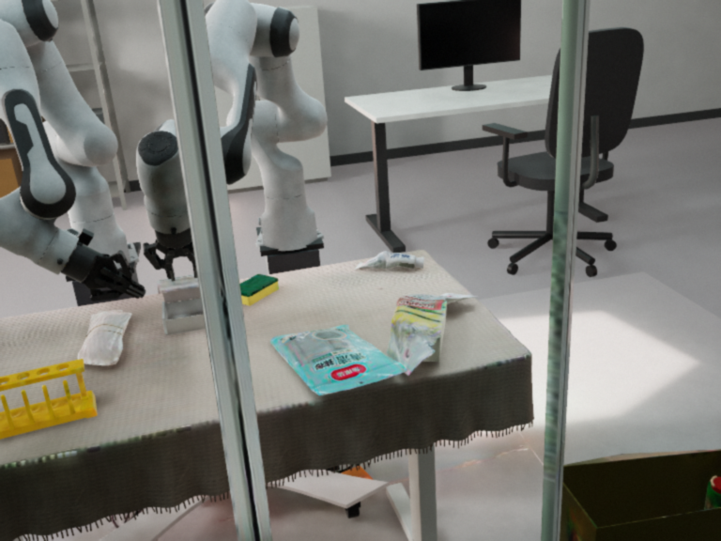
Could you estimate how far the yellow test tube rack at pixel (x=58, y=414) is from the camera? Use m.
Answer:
1.26 m.
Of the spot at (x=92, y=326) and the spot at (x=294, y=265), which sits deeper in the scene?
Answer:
The spot at (x=294, y=265).
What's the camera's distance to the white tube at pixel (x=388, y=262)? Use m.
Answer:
1.78 m.
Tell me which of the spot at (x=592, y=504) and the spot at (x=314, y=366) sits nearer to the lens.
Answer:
The spot at (x=314, y=366).
